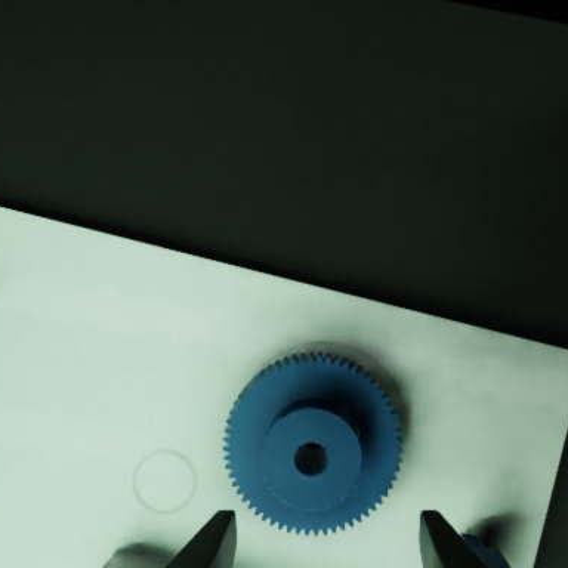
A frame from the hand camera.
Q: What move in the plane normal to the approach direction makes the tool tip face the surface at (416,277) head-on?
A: The end effector points straight at the surface at (416,277) after shifting 3.3 centimetres to the right and 4.9 centimetres up.
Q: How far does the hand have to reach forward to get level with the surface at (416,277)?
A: Along the gripper's pointing direction, the surface at (416,277) lies ahead of the fingertips by 7.0 centimetres.
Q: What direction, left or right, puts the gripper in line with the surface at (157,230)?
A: Aligning the TCP with the surface at (157,230) requires a shift to the left.
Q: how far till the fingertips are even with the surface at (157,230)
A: The axial distance from the jaws to the surface at (157,230) is 7.4 centimetres.
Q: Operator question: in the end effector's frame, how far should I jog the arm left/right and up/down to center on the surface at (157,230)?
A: The sideways and vertical offset from the gripper's axis to the surface at (157,230) is 6.7 centimetres to the left and 6.7 centimetres up.
